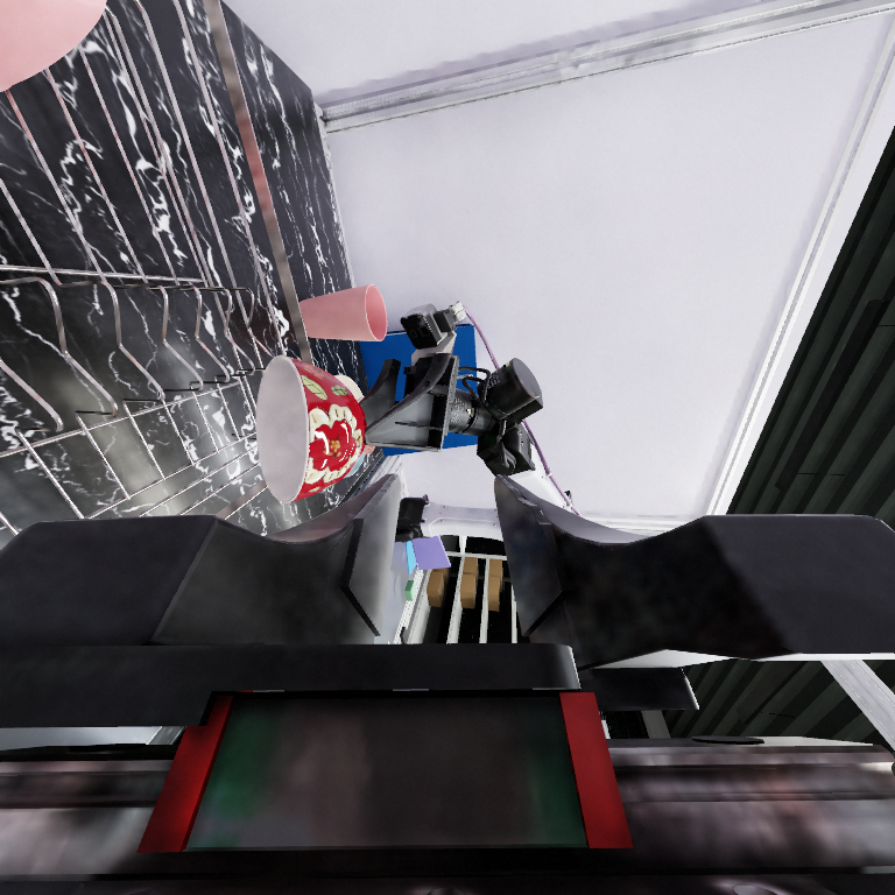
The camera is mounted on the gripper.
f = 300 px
<question>What left-right shift would put the TCP in line with the pink cup at (339,317)?
(A) 16.5 cm right
(B) 16.5 cm left</question>
<answer>B</answer>
<question>How far are the gripper fingertips from the red bowl at (295,439)?
(A) 11.0 cm
(B) 43.3 cm
(C) 21.9 cm</question>
<answer>C</answer>
<question>Please say if the metal wire dish rack at (164,404) is on the left or right of the tool.
(A) left
(B) right</question>
<answer>A</answer>
